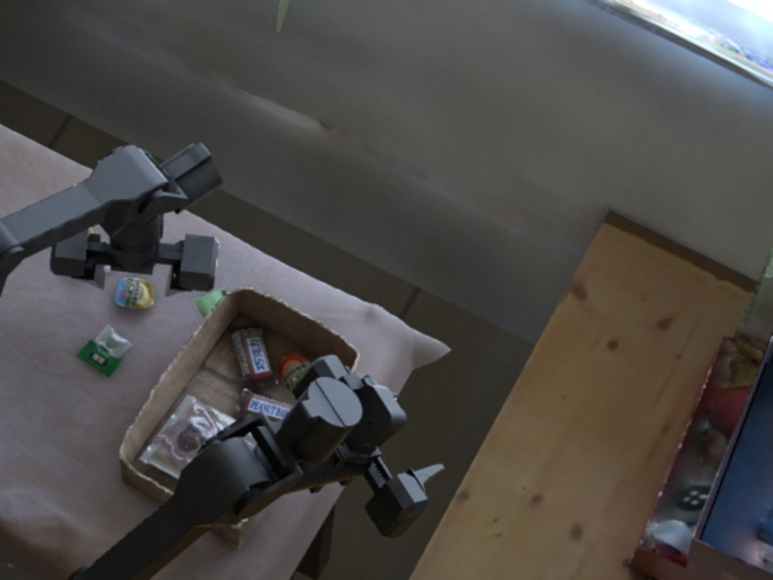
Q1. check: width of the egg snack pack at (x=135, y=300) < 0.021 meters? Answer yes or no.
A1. No

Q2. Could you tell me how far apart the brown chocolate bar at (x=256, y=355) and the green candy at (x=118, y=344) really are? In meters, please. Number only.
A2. 0.16

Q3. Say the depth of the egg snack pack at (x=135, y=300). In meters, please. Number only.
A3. 3.54

